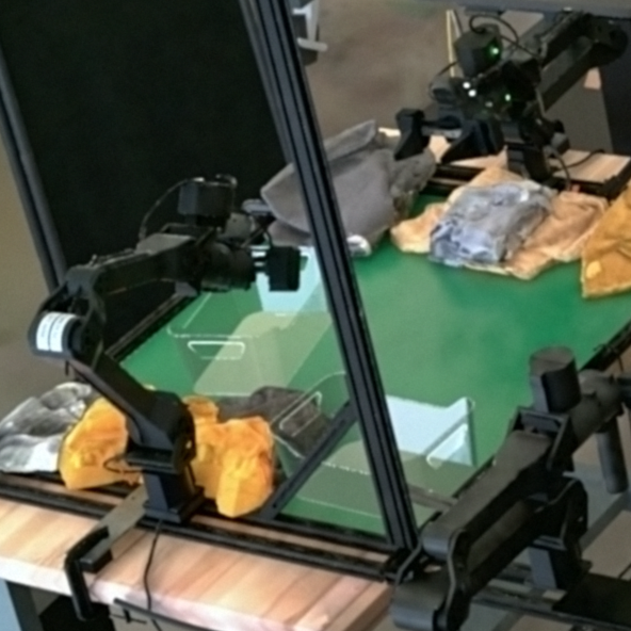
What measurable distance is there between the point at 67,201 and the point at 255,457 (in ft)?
6.61

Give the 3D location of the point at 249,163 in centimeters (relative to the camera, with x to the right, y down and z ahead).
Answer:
(-12.9, -29.9, 637.2)

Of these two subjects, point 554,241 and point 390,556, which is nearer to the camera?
point 390,556

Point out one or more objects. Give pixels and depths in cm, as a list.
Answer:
- blue gray towel (485, 235): 471.6 cm
- peach towel (578, 216): 476.5 cm

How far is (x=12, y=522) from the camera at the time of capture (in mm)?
4445

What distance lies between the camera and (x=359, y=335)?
398.1cm

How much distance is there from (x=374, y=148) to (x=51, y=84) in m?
1.21

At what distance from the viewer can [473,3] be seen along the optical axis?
17.359 ft

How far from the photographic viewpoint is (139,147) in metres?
6.25

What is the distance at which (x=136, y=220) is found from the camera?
629.4 cm

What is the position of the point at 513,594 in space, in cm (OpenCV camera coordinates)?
(24.4, 34.5, 399.8)

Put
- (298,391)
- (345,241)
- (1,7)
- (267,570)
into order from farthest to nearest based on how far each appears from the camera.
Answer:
1. (1,7)
2. (298,391)
3. (267,570)
4. (345,241)

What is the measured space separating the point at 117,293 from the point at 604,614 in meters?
2.56

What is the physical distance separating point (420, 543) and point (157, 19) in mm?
2604

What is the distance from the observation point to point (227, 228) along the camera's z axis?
14.437ft

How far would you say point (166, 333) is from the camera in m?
4.82

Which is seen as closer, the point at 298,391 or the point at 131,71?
the point at 298,391

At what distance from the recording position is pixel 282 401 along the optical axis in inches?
176.27
